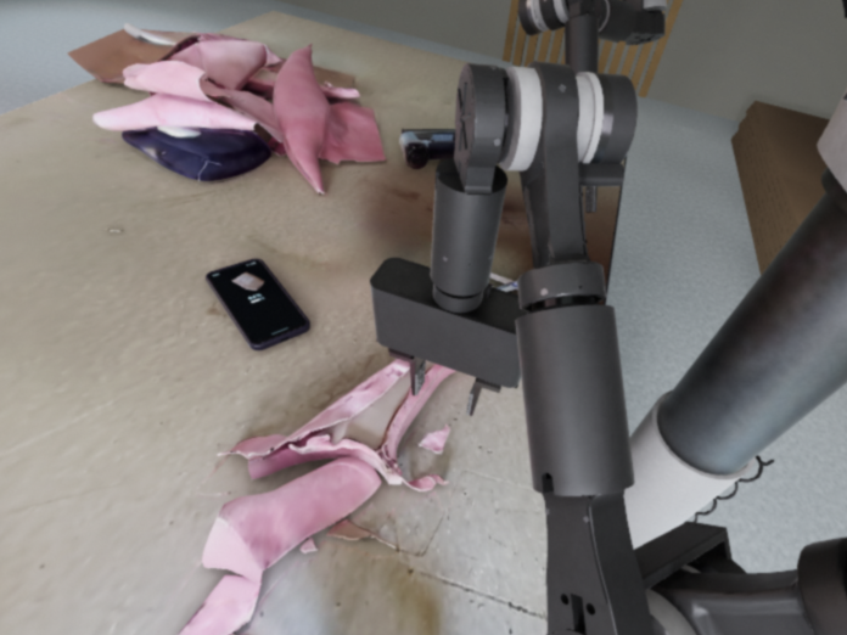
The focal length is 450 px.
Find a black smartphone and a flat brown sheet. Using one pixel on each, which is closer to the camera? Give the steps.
Black smartphone: pixel (276, 324), depth ~ 62.0 cm
Flat brown sheet: pixel (101, 57), depth ~ 101.5 cm
Comparison: 62.0 < 101.5
Answer: black smartphone
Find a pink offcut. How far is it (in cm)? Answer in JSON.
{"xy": [196, 106], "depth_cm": 80.5}
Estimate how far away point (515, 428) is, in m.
0.582
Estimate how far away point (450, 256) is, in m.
0.326
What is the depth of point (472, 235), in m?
0.311
